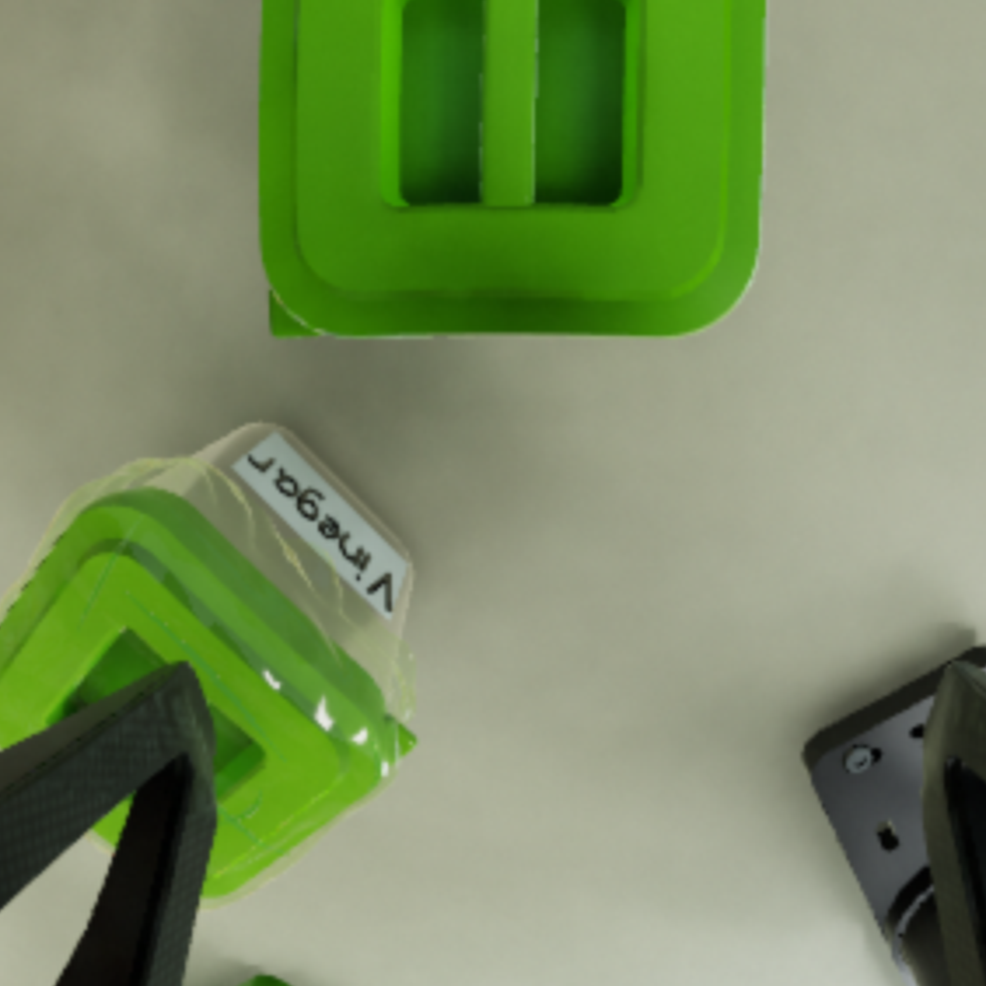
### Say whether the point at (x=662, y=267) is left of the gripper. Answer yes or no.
no

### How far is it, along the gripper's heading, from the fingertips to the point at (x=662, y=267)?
Along the gripper's pointing direction, the point at (x=662, y=267) lies ahead of the fingertips by 4 cm.

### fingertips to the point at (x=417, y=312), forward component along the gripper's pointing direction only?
Along the tool axis, the point at (x=417, y=312) sits beyond the tool tip by 4 cm.

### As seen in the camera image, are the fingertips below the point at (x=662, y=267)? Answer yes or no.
Yes.

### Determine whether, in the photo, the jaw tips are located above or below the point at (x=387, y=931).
In the photo, the jaw tips are above the point at (x=387, y=931).

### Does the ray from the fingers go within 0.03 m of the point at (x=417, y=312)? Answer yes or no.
no

